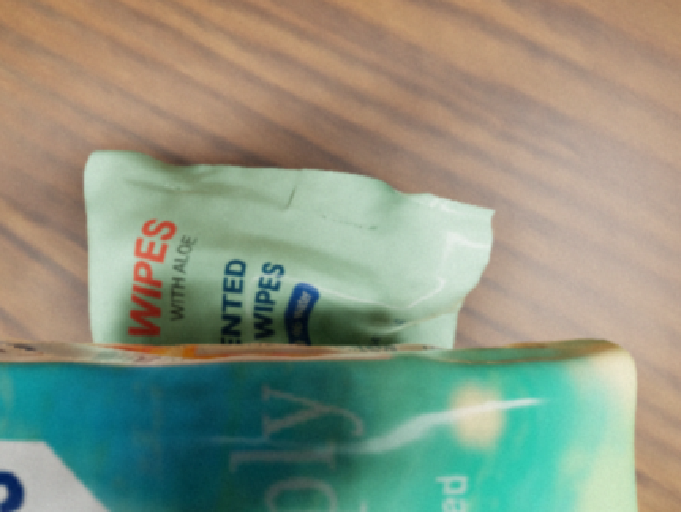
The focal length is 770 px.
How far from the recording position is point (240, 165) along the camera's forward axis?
161 mm

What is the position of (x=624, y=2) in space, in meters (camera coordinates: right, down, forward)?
(0.059, -0.053, 0.165)

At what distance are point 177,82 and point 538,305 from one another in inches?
3.49

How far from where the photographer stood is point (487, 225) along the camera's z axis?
0.452 ft

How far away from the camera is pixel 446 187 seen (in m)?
0.163

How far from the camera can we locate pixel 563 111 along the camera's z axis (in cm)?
16.5

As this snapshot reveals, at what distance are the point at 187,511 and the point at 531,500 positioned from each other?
0.031 metres

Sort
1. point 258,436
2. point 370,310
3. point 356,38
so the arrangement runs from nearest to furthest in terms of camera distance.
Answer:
point 258,436 < point 370,310 < point 356,38

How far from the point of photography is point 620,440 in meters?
0.071

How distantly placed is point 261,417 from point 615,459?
33 mm

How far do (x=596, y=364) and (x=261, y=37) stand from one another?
11.2 centimetres

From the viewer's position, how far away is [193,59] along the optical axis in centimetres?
16.0

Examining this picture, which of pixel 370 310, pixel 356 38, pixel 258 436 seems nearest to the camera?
pixel 258 436

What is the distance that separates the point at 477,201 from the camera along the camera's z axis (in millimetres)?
164

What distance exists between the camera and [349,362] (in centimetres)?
7.2

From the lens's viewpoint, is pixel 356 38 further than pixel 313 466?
Yes

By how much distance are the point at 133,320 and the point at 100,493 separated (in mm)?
75

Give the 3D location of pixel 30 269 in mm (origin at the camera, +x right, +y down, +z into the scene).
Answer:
(-64, 3, 159)

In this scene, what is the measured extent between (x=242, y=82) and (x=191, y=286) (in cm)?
4.8

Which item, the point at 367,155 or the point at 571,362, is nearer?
the point at 571,362

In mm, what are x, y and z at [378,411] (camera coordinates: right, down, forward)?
(3, 14, 69)

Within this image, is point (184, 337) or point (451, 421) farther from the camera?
point (184, 337)

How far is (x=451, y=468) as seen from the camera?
0.225ft
